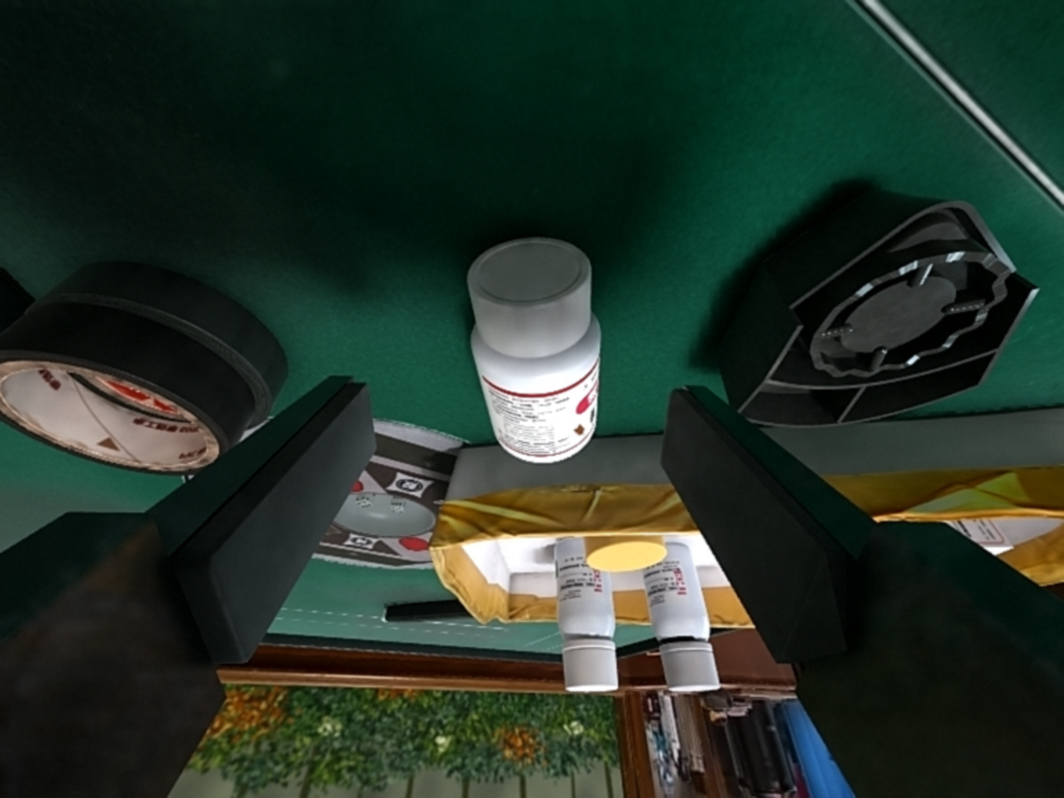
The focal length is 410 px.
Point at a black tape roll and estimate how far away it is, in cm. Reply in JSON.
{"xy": [219, 410], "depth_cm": 11.9}
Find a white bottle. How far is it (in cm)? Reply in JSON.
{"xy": [582, 613], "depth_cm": 23.7}
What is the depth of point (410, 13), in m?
0.077
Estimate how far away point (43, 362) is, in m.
0.098
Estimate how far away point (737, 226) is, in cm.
11.0
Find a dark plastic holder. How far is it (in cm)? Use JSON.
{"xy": [905, 312], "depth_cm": 9.9}
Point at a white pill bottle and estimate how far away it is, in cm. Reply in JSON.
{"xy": [554, 406], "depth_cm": 11.1}
